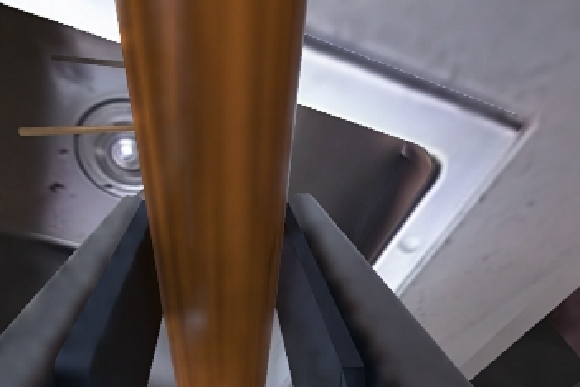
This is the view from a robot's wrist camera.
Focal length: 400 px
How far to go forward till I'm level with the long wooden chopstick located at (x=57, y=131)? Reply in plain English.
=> The gripper's remaining advance to be level with the long wooden chopstick located at (x=57, y=131) is 31.5cm.
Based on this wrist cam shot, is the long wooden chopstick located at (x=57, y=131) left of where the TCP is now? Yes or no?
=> Yes
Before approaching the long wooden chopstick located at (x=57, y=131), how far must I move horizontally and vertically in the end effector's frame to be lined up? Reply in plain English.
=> To line the gripper up with the long wooden chopstick located at (x=57, y=131) in its own frame, it should move 15.3cm to the left and 3.0cm down.
